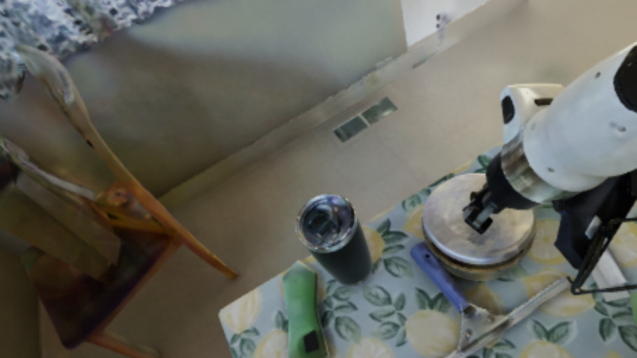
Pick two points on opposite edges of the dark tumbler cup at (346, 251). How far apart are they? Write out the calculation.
Actual size ~ 7.6 cm
Edges: (323, 267), (366, 240)
Apparent size = sqrt((366 - 323)**2 + (267 - 240)**2) = 51 px
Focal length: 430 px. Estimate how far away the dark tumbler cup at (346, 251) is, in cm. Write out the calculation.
Distance = focal length * actual size / apparent size = 430 * 7.6 / 51 = 64.1 cm
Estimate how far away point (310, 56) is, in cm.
172.7
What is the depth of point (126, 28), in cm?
134.6
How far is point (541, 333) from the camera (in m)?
0.607
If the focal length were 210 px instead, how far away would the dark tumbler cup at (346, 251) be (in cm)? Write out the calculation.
Distance = focal length * actual size / apparent size = 210 * 7.6 / 51 = 31.3 cm
